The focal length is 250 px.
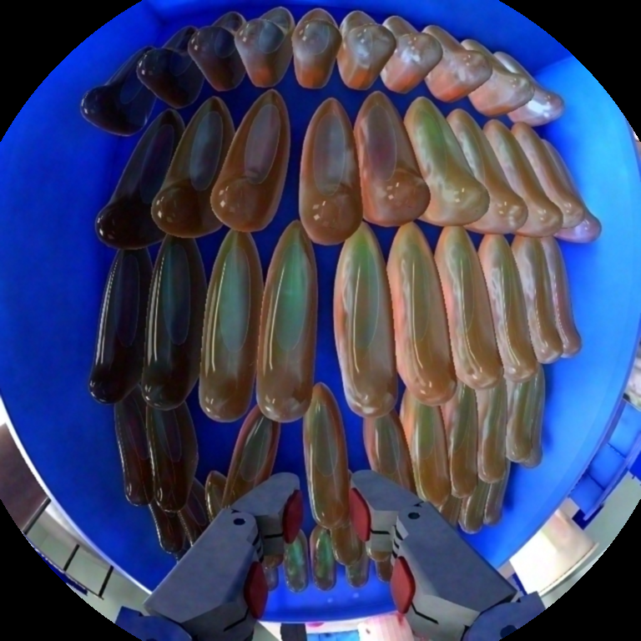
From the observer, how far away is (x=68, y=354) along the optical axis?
0.328ft

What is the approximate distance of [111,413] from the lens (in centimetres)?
13.6

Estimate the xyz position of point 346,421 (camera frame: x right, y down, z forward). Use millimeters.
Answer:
(18, 69, 165)

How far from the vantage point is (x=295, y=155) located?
12.3 centimetres

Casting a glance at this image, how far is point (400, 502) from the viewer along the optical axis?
0.344 ft

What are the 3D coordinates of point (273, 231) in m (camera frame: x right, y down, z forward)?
(-0.026, -0.049, 0.133)

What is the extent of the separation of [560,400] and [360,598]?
28.7 cm

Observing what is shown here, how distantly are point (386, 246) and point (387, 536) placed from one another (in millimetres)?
164

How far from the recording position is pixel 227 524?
8.6 centimetres

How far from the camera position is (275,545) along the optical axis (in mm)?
98

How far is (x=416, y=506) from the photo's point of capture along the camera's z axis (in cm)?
9.7

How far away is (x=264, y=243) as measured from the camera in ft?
0.439

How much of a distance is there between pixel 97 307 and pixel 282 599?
1.085ft

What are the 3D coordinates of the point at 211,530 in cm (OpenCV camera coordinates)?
(-5.0, 9.6, 8.0)

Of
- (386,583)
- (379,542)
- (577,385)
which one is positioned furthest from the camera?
(386,583)

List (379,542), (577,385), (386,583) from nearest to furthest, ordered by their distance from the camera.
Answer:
(379,542), (577,385), (386,583)

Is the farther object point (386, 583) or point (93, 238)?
point (386, 583)

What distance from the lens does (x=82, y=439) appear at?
10.2 cm

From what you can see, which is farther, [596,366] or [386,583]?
[386,583]

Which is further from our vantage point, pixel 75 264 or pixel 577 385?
pixel 577 385

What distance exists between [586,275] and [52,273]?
0.365 metres

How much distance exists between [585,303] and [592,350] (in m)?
0.037

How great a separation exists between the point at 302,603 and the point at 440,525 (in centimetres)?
23.4
